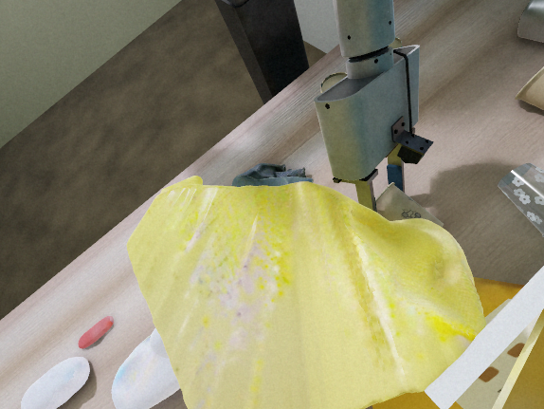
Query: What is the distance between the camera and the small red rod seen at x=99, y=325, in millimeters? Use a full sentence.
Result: The small red rod seen at x=99, y=325 lies at roughly 487 mm from the camera.
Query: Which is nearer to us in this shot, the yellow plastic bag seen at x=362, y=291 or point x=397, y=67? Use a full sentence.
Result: Of point x=397, y=67 and the yellow plastic bag seen at x=362, y=291, the one nearer the lens is the yellow plastic bag seen at x=362, y=291.
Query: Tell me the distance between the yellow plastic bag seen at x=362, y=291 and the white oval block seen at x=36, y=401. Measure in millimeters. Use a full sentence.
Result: The distance from the yellow plastic bag seen at x=362, y=291 to the white oval block seen at x=36, y=401 is 577 mm.
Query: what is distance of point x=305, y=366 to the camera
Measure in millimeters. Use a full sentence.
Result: The camera sees point x=305, y=366 at a depth of 188 mm.
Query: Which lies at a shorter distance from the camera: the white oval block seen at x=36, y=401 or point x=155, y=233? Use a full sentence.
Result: Of the white oval block seen at x=36, y=401 and point x=155, y=233, nearest the camera position is point x=155, y=233.
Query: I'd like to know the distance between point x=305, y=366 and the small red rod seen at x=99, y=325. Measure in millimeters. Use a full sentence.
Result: The small red rod seen at x=99, y=325 lies at a distance from point x=305, y=366 of about 467 mm.
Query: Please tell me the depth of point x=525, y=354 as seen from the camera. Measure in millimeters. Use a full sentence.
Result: Measured from the camera, point x=525, y=354 is 115 mm away.
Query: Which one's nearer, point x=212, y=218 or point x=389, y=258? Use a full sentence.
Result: Between point x=212, y=218 and point x=389, y=258, the one closer to the camera is point x=389, y=258.
